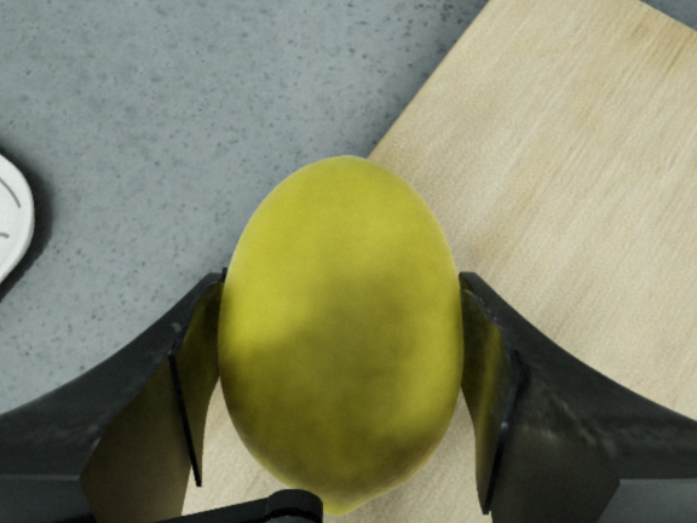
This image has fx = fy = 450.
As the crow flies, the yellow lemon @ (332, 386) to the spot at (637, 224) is 15.7 centimeters.
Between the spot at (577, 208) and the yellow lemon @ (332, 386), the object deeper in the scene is the spot at (577, 208).
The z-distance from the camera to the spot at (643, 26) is 19.9 centimeters.
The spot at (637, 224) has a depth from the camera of 18.0 centimeters.
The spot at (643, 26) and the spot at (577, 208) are 9.3 centimeters apart.
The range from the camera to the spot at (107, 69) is 21.6 centimeters.
